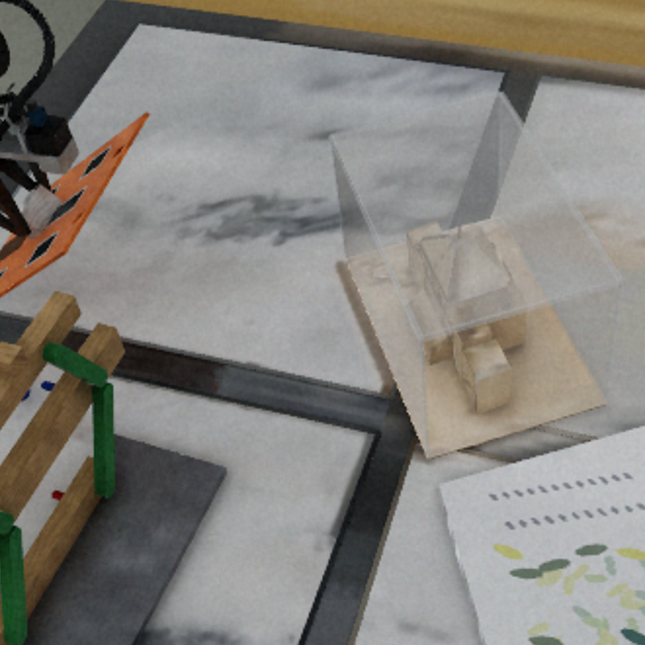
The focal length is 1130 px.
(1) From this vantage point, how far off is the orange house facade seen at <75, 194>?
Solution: ~112 cm
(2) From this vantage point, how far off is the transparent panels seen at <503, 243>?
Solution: ~100 cm
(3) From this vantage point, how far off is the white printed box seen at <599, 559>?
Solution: ~97 cm
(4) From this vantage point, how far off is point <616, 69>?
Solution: ~143 cm
